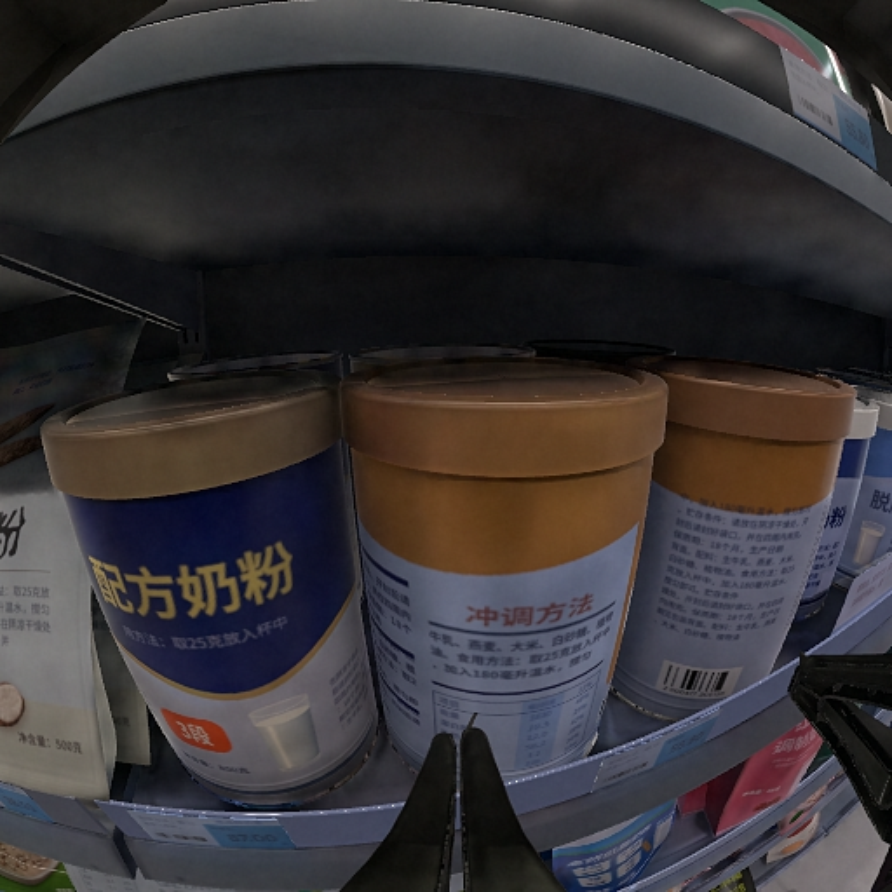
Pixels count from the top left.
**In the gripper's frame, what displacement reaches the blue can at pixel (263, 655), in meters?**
left: 0.072m, then down: 0.030m, then forward: 0.053m

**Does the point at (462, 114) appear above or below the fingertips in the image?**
above

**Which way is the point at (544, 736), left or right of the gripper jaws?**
right

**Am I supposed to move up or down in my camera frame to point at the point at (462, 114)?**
up

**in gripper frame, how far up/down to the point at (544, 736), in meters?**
down: 0.080m

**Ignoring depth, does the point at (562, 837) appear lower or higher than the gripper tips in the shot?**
lower

